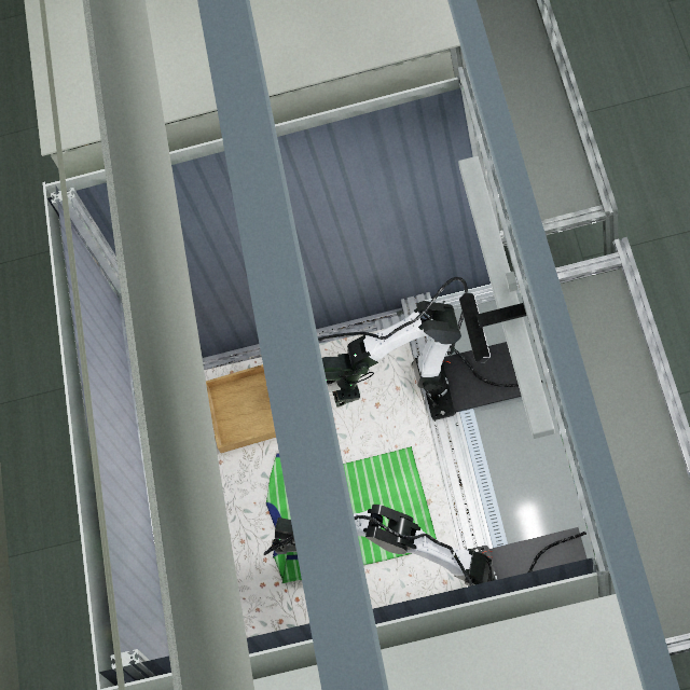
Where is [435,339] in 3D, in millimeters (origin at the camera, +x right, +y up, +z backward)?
(241, 16, -4054)

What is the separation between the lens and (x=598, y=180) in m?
4.636

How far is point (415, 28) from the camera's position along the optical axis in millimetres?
3771

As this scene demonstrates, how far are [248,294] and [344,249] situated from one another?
32.5 cm

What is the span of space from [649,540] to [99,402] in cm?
156.2

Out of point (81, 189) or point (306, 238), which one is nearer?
point (81, 189)

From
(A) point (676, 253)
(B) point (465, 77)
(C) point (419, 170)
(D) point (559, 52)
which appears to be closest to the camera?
(B) point (465, 77)

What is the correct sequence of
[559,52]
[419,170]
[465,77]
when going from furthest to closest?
[559,52] > [419,170] > [465,77]

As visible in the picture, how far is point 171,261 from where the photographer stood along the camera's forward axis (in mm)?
2408

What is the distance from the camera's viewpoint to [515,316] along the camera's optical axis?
135.34 inches

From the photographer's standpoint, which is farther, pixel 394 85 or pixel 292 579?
pixel 292 579

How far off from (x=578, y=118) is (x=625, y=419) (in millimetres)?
1027

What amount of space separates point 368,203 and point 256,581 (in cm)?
110.6

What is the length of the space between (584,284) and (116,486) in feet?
5.407

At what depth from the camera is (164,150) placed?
2611 mm

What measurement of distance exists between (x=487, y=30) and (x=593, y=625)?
2555mm

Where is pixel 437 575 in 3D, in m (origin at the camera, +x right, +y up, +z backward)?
(0.254, -0.634, -4.164)

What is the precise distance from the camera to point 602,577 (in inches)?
122.62

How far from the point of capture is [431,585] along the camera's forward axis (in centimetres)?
415.3

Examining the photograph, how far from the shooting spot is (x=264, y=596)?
422.3 centimetres

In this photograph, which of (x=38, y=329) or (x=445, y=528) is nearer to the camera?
(x=445, y=528)

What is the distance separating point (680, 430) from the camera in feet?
13.875

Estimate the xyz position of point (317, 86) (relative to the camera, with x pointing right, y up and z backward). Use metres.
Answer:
(-0.069, 0.647, -3.789)
